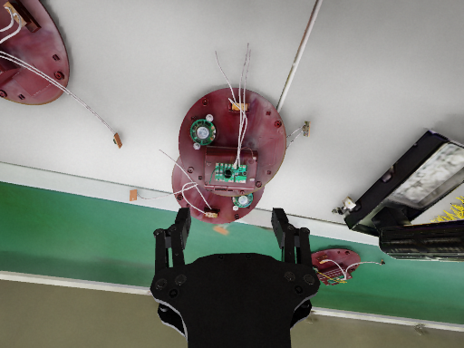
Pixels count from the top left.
The horizontal offset in the image from the tool tip to the open rectangular box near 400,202 is 23.7 cm to the right.
The distance from the fingertips to pixel 109,201 is 24.5 cm.
Ignoring sideways offset, the open rectangular box is ahead of the fingertips along the approach axis by 7.2 cm.
For the fingers to line up with pixel 138,240, the hand should shift 17.8 cm to the left.
Pixel 178,177 sits 11.0 cm from the gripper's fingertips.
